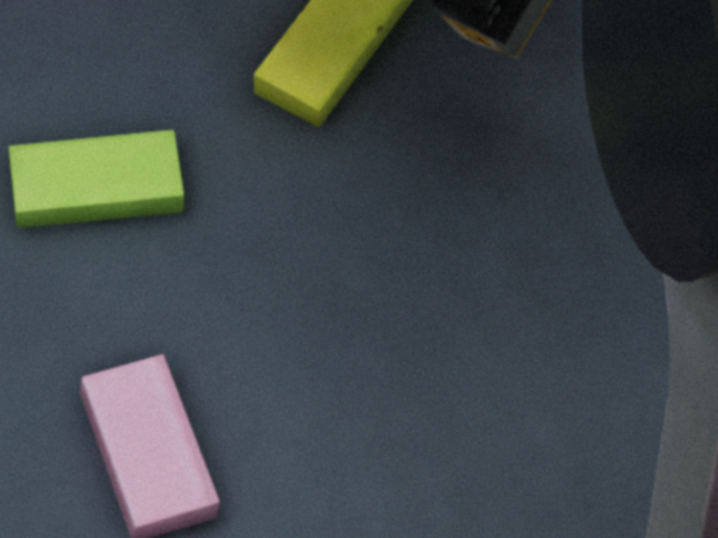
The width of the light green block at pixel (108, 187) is 3.2 cm.
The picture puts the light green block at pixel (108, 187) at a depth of 78.6 cm.
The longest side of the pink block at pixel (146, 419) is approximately 6.4 cm.
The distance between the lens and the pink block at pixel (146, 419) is 74.0 cm.
